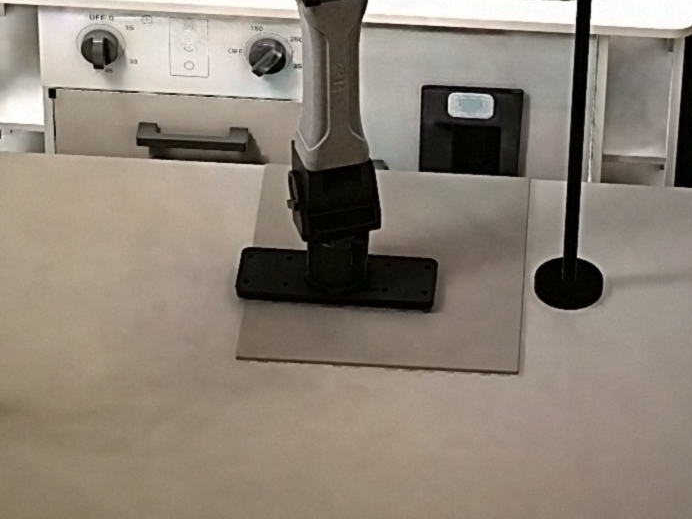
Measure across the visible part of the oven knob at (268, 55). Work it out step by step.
Physical size ≈ 4.2 cm
Endpoints: (249, 60), (286, 52)
Size in the image = √((286 − 249)² + (60 − 52)²) = 38 px
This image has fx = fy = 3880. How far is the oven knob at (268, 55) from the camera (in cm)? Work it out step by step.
Depth = focal length × physical size / size in the image = 3880 × 4.2 / 38 = 428.8 cm
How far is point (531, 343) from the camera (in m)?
3.87
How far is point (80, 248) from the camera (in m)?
3.97
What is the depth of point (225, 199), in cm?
404.0
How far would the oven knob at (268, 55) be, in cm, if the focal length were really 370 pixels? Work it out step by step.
Depth = focal length × physical size / size in the image = 370 × 4.2 / 38 = 40.9 cm
